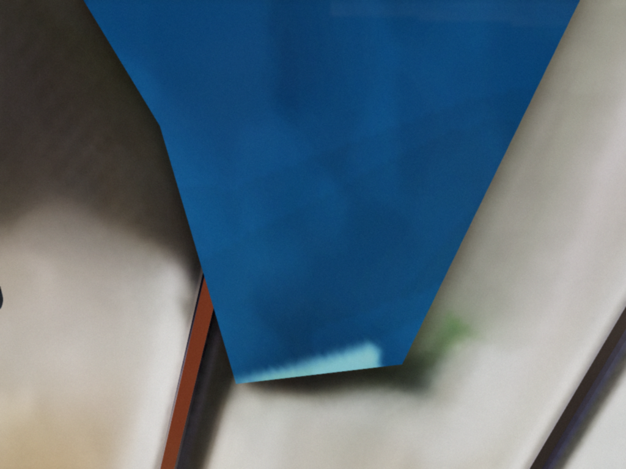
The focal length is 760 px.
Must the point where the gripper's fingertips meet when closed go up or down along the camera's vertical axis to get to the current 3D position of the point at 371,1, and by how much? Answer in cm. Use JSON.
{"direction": "up", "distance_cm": 2.4}

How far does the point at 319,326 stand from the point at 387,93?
0.035 meters

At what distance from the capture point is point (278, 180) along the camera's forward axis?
0.313ft

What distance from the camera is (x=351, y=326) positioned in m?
0.107

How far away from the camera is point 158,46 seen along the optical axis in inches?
3.42

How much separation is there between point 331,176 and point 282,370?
32 millimetres

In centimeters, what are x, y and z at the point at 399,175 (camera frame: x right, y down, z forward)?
(1.1, -0.7, 9.5)

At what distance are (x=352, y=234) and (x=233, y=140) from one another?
0.066 feet

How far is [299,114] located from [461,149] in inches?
0.81

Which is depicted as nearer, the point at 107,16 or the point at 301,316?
the point at 107,16

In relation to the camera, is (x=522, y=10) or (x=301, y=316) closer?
(x=522, y=10)

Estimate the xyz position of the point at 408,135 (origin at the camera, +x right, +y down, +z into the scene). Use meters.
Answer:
(0.012, -0.012, 0.093)

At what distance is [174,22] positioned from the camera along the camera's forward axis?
0.085 meters

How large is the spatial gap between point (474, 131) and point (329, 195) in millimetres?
20

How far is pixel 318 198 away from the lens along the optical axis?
0.097 meters

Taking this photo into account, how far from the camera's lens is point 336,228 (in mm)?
99

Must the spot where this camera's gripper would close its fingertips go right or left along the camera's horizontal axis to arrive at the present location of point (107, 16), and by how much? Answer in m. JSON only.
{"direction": "left", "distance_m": 0.023}

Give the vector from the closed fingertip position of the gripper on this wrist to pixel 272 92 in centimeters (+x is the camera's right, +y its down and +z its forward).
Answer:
(-0.5, -1.5, 1.3)

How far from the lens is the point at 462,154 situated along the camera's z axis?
0.308 feet

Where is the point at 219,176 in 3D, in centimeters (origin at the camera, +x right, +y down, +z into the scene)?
(-1.2, -0.7, 9.5)

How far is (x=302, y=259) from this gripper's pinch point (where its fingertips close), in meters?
0.026

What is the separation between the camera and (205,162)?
0.094 m

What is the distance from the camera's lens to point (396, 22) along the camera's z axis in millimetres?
86

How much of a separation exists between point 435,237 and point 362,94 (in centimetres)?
2.2

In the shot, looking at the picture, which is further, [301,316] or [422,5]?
[301,316]
